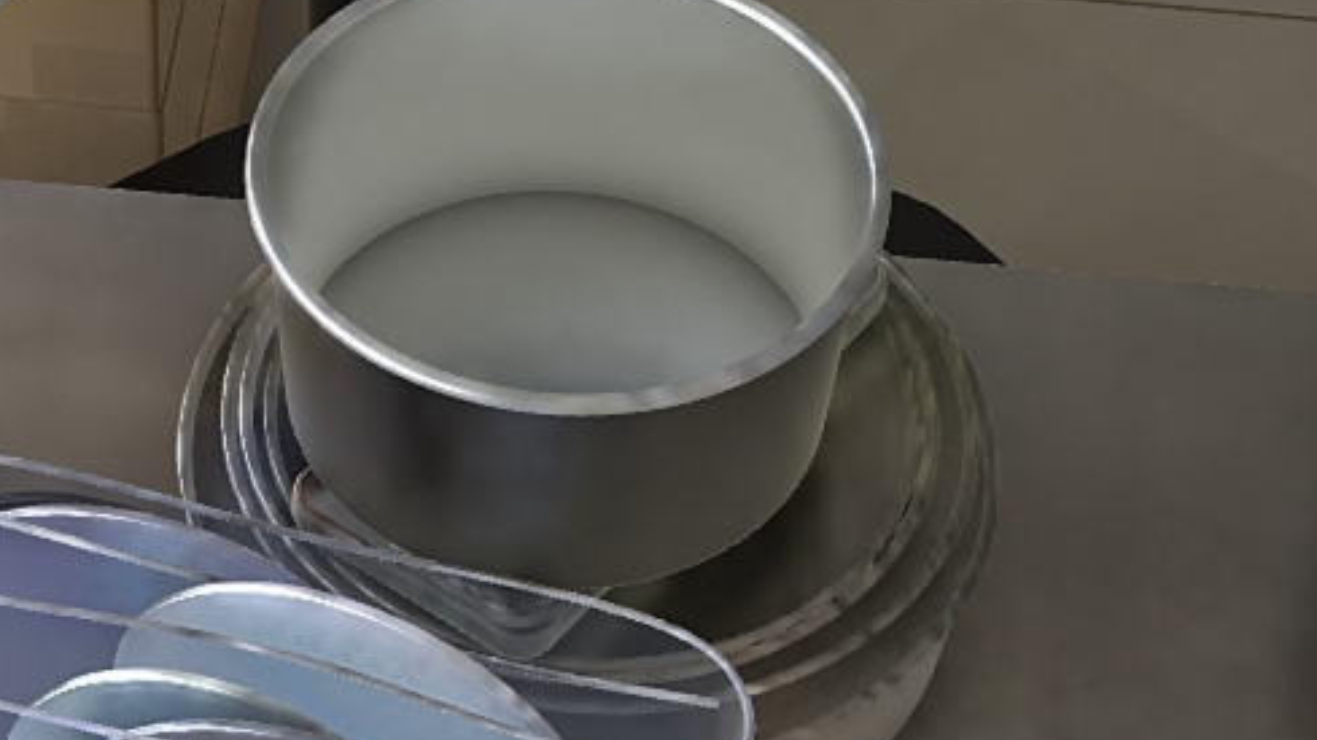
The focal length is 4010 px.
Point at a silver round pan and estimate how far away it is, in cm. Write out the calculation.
Pixel: (496, 302)
Opposite edges: (245, 194), (845, 329)
Apparent size = √((845 − 245)² + (329 − 194)²) = 615 px
Real size ≈ 14.4 cm
Distance = focal length × real size ÷ apparent size = 4010 × 14.4 ÷ 615 = 93.9 cm
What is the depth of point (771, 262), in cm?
103.4
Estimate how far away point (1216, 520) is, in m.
1.090
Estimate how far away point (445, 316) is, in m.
1.022
